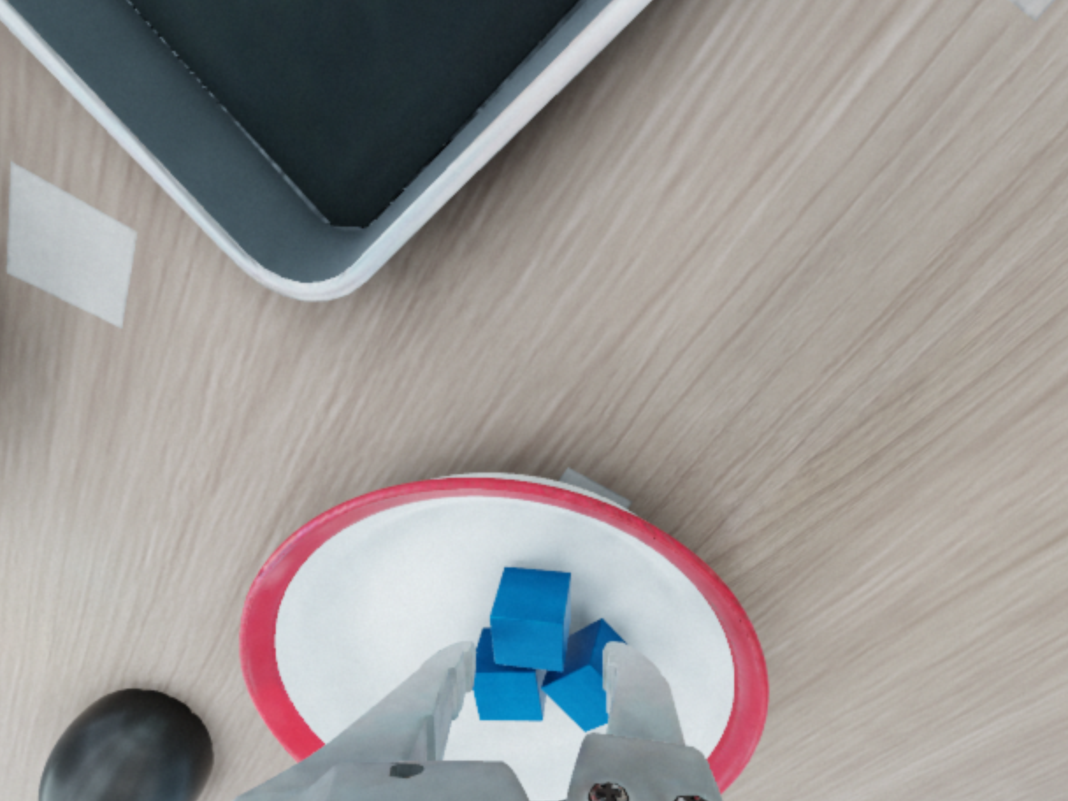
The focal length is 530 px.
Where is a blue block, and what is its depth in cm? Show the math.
Pixel: (524, 598)
Edges: (525, 667), (534, 569)
Size in pixels = √((534 − 525)² + (667 − 569)²) = 98 px
Actual size ≈ 2.8 cm
Depth = focal length × actual size ÷ size in pixels = 530 × 2.8 ÷ 98 = 15.1 cm
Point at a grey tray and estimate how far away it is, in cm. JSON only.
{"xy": [211, 164], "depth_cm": 10.5}
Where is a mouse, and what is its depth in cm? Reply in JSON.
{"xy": [144, 784], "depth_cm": 20.5}
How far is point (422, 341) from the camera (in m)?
0.135
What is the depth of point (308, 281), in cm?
10.5
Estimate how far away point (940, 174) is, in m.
0.107
